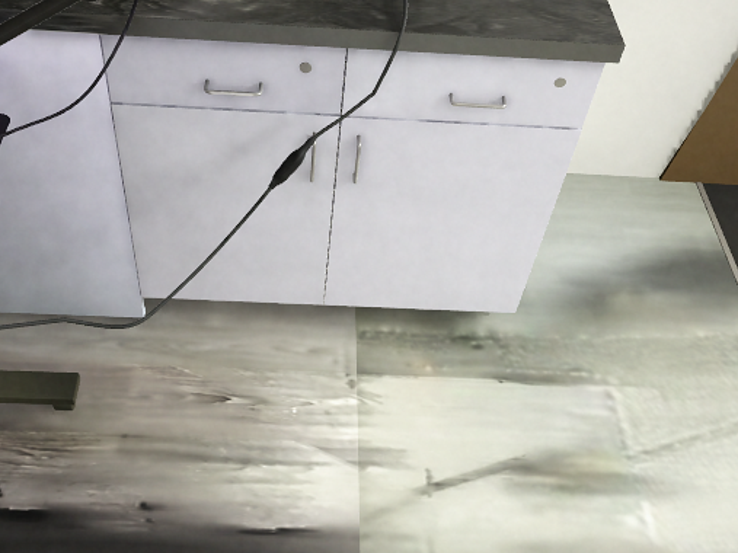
When you look at this photo, can you tell me which of the two, the surface at (171, 307) or the drawer at (322, 92), is positioned farther away from the camera that took it?
Answer: surface at (171, 307)
Work out how far the surface at (300, 31) is from the camera's viewpoint. Use metres. Digits only.
Answer: 1.41
Report the depth value at the surface at (708, 24). Use metres. Digits only.
Answer: 2.15
Tell me the distance from the viewpoint to the surface at (593, 547). Use metres. Digits only.
Answer: 1.79
does the surface at (3, 121) sit further than 3 metres away from the lens
Answer: nope
Is the separation between the surface at (130, 464) and the camera under 0.8 metres?
Answer: nope
What's the range from the camera to the surface at (339, 365) in metres? Digits only.
Answer: 2.01
what is distance between the drawer at (322, 92) and the surface at (130, 464)
Use metres. Digits only.
Answer: 0.88
